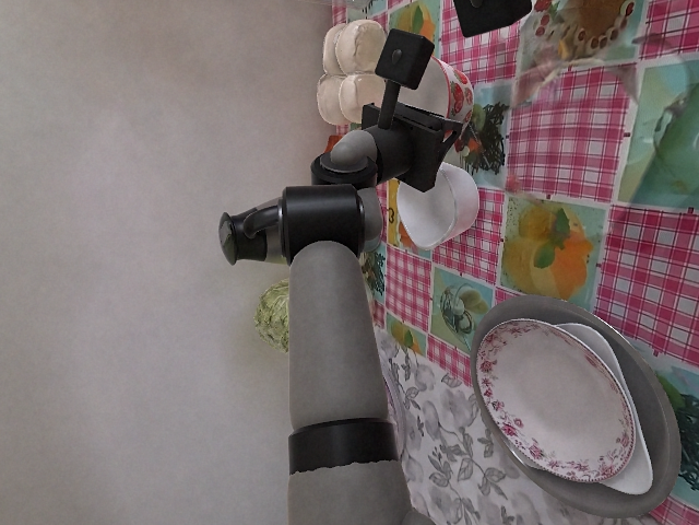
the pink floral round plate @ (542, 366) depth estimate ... 463 millimetres
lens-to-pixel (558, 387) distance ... 451 millimetres
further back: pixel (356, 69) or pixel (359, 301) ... pixel (356, 69)
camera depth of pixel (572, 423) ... 446 millimetres
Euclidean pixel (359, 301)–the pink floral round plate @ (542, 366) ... 307 millimetres
